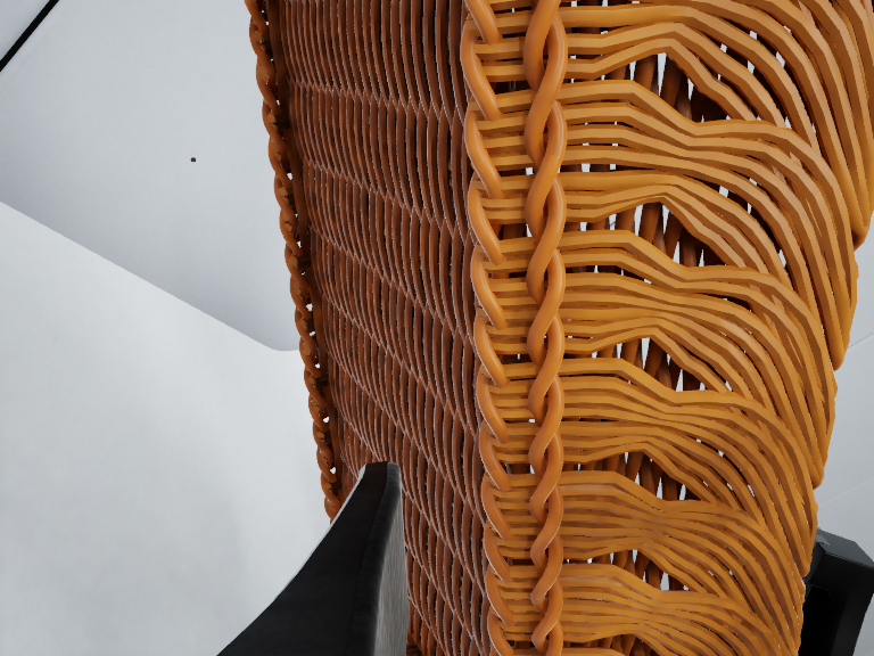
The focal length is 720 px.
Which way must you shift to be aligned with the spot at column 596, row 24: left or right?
Left!
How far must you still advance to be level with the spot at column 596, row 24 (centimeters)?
About 1.5 centimeters.
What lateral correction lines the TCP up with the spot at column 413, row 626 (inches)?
It's 1.9 inches to the left.
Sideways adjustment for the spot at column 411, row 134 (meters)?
Best guess: 0.047 meters to the left.
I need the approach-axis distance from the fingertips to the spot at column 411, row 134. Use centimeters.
Roughly 5.8 centimeters.
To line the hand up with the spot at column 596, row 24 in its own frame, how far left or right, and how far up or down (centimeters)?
Shift 2.0 centimeters to the left and 7.2 centimeters up.
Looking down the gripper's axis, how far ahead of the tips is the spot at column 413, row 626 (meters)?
About 0.090 meters along the axis.
